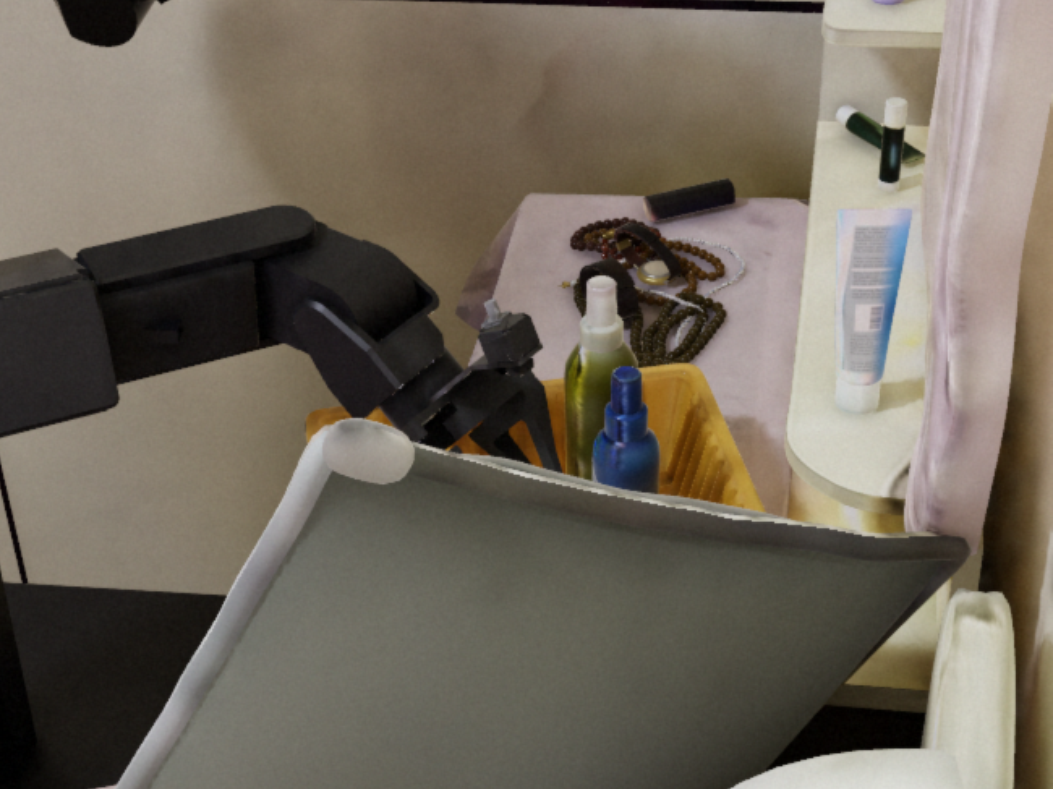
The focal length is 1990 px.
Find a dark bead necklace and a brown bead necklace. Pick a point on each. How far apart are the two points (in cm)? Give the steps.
Dark bead necklace: at (681, 355), depth ≈ 147.4 cm
Brown bead necklace: at (718, 264), depth ≈ 156.9 cm
Offset across the image ≈ 8.7 cm
Depth offset = 156.9 − 147.4 = 9.5 cm
Distance = √(offset across the image² + depth offset²) = √(8.7² + 9.5²) = 12.9 cm
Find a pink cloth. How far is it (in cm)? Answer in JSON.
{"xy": [1005, 138], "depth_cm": 96.4}
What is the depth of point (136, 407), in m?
2.170
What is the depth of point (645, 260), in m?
1.589
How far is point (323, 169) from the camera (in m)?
1.948
